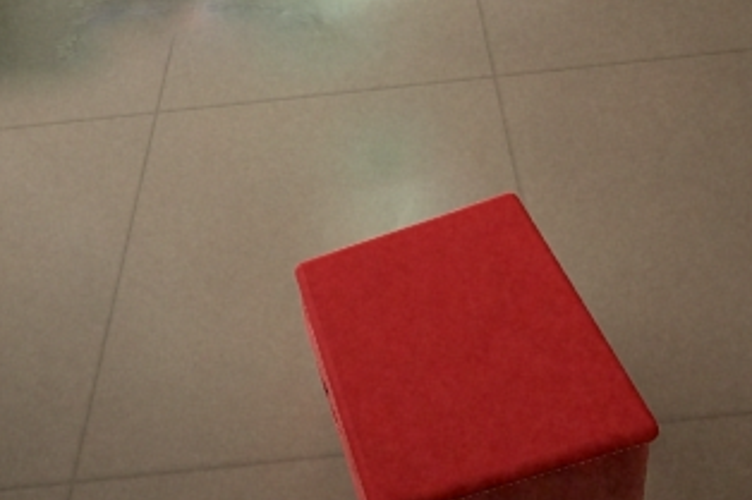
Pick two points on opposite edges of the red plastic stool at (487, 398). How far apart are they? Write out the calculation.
Actual size ≈ 28.0 cm
Edges: (340, 443), (618, 358)
Size in pixels = sqrt((618 - 340)^2 + (443 - 358)^2) = 291 px
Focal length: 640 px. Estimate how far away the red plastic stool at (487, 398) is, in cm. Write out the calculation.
Distance = focal length * actual size / size in pixels = 640 * 28.0 / 291 = 61.6 cm
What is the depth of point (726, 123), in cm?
137.5
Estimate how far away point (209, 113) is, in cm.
149.9
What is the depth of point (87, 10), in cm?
176.9
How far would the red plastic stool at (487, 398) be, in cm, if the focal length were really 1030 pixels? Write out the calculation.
Distance = focal length * actual size / size in pixels = 1030 * 28.0 / 291 = 99.1 cm
